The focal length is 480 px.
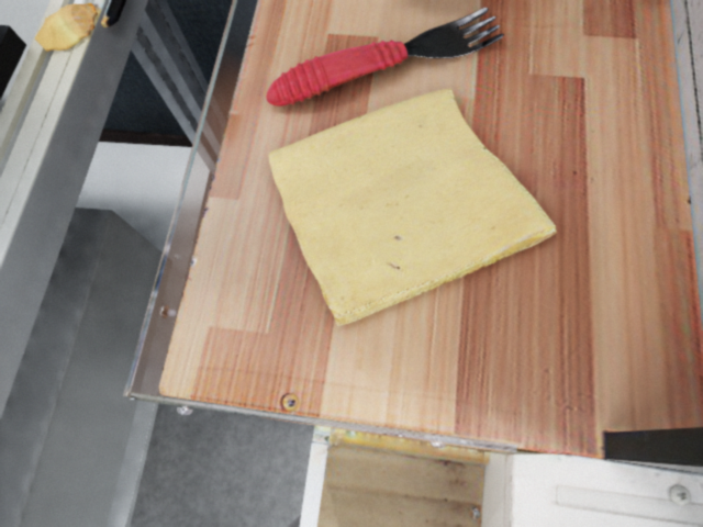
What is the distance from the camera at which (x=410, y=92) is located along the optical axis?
28.0cm

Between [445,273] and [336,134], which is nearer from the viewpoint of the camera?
[445,273]

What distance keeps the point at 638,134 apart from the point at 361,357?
0.191m

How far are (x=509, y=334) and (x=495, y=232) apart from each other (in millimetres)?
50

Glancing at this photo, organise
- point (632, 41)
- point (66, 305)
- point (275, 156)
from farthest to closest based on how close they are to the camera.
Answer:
1. point (66, 305)
2. point (632, 41)
3. point (275, 156)

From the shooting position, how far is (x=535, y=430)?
0.702ft

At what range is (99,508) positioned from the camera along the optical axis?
0.531 m

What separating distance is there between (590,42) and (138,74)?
67.1 centimetres

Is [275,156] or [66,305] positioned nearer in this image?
[275,156]

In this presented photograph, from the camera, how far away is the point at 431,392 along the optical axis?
222 millimetres

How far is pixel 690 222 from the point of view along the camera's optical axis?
0.242 meters

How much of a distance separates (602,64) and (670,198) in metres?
0.089

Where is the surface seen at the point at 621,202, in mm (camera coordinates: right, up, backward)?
(138, 31, -248)

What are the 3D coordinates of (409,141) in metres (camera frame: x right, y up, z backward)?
(0.031, 0.066, -0.260)

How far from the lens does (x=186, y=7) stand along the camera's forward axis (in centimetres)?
60.4

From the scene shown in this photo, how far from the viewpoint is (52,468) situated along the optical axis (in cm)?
45.0

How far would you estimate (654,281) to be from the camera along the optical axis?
0.233 meters
